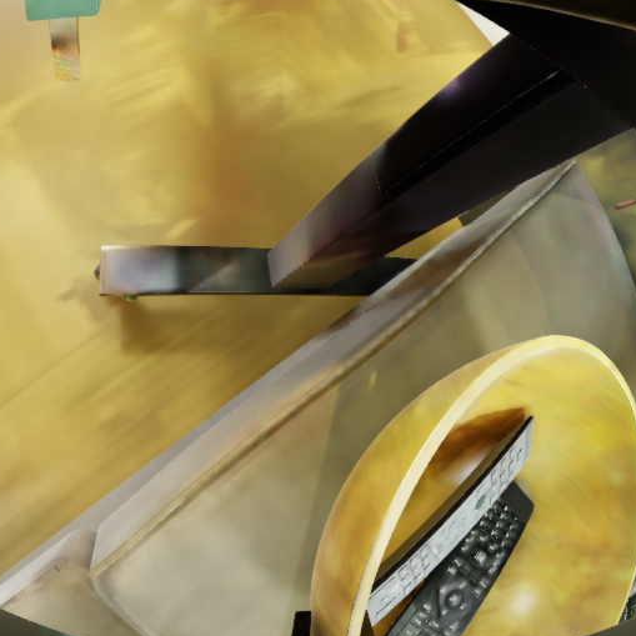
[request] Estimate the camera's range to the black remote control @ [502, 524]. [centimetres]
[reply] Looks like 26.5cm.
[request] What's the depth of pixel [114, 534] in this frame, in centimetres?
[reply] It's about 26.0cm away.
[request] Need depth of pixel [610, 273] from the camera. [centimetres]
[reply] Close to 49.3cm.
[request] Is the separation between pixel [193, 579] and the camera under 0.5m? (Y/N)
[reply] Y
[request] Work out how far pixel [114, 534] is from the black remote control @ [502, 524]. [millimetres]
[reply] Close to 301mm.
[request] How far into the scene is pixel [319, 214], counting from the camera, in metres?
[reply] Maybe 0.469m.
